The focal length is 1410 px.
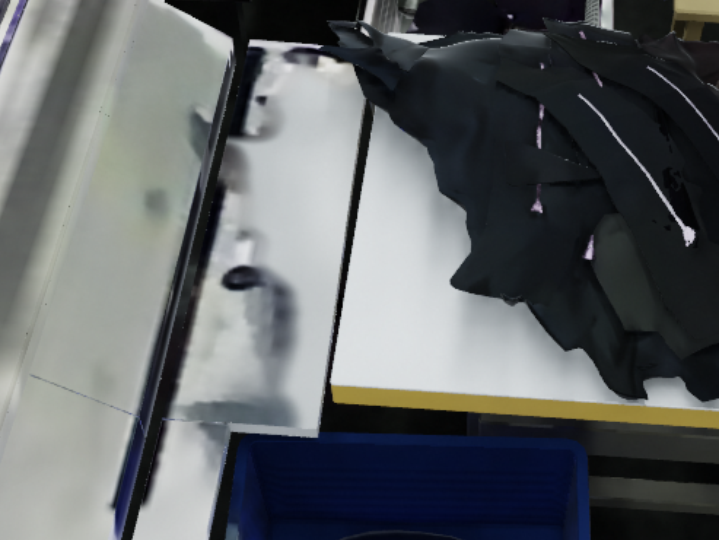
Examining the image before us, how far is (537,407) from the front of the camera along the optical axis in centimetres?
152.1

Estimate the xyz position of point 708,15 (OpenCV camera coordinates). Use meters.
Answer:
(0.575, -0.422, 2.290)

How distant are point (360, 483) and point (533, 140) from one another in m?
0.450

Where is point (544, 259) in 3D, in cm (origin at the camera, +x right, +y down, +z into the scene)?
(19.9, -1.2, 150.8)

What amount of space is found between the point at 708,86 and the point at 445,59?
0.333 meters

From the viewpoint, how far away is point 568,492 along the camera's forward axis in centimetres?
165.0

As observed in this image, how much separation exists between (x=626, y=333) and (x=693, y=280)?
10.4 cm

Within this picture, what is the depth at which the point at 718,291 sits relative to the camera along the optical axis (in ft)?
4.989

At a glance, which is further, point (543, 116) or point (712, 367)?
point (543, 116)

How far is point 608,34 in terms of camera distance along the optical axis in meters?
1.787

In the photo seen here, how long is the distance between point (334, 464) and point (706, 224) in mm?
510

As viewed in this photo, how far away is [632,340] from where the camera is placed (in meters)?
1.485

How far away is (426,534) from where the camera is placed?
1660 millimetres

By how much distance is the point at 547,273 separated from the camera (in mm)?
1502

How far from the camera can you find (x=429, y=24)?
88.52 inches
